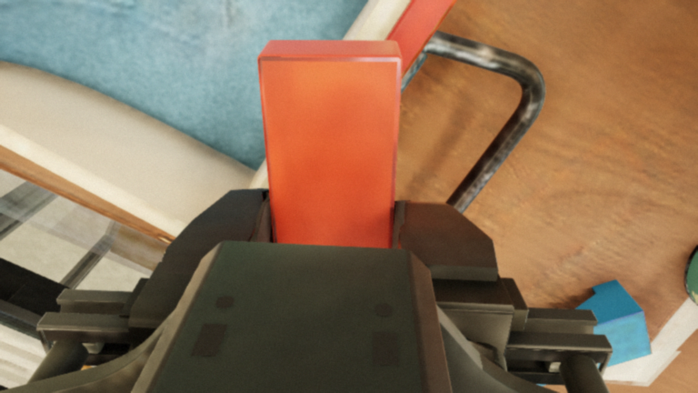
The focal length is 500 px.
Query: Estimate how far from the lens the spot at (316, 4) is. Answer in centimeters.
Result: 16.7 cm
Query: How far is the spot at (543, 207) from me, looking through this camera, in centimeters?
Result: 24.4 cm
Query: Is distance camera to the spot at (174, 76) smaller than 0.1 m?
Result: Nope
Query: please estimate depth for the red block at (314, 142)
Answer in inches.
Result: 4.1 in
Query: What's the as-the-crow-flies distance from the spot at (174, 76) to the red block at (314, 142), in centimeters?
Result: 10.4 cm
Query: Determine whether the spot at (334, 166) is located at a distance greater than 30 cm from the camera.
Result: Nope
